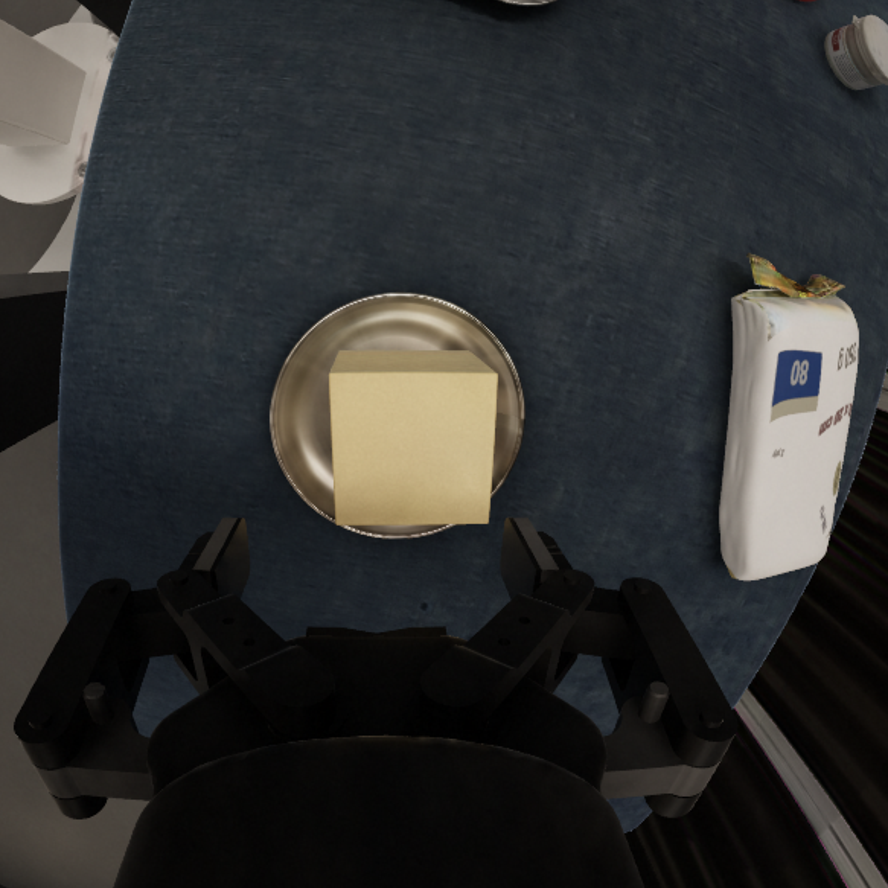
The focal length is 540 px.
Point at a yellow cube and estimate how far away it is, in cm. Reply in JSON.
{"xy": [444, 448], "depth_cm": 22.7}
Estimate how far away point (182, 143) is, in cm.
24.1
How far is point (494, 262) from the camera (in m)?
0.266
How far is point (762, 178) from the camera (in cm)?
24.1
